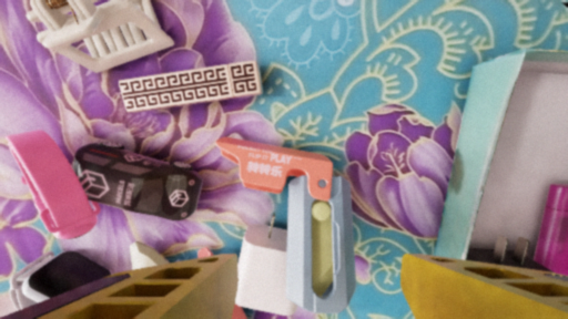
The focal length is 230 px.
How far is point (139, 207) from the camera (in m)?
0.130
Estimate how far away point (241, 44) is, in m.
0.138
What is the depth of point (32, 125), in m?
0.146
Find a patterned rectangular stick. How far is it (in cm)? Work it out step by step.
Location: (222, 86)
Endpoints: (122, 97), (260, 76)
Apparent size = √((260 − 122)² + (97 − 76)²) = 140 px
Actual size ≈ 8.0 cm
Depth = focal length × actual size / apparent size = 230 × 8.0 / 140 = 13.1 cm
